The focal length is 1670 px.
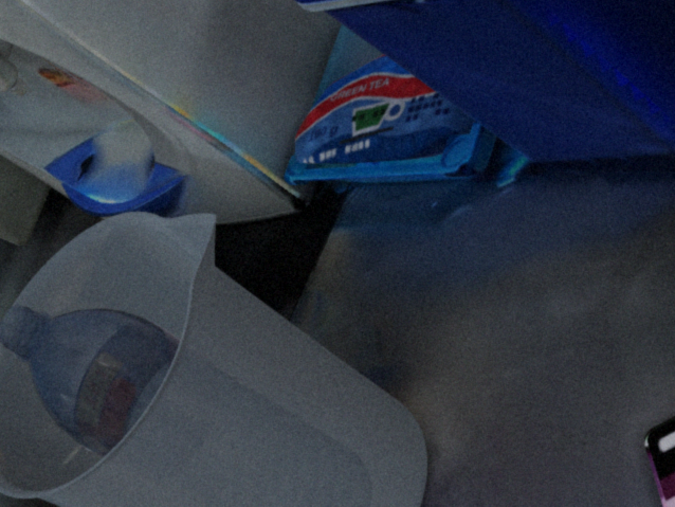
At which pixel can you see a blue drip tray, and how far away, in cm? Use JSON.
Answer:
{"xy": [91, 204], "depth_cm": 147.8}

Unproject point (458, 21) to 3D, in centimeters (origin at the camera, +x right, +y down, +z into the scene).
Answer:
(7.7, -14.7, 105.7)

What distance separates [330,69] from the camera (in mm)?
1411

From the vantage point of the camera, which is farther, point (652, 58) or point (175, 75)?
point (175, 75)

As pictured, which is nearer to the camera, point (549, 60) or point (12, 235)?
point (549, 60)

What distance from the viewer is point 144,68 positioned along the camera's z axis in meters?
1.289

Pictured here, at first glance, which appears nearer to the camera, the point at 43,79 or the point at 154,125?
the point at 154,125

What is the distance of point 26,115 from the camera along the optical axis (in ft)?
4.894

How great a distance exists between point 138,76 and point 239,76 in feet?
0.340

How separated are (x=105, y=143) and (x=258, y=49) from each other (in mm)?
204

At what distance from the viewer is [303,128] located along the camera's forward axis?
1.363 metres

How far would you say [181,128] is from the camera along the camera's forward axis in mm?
1333

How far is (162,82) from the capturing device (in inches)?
51.22

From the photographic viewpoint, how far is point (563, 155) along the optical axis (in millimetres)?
1214

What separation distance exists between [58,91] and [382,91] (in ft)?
1.028

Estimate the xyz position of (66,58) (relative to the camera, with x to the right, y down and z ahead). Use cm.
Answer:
(-20.6, -14.8, 126.7)

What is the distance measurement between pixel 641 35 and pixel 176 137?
17.14 inches

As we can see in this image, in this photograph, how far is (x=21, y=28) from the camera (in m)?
1.241
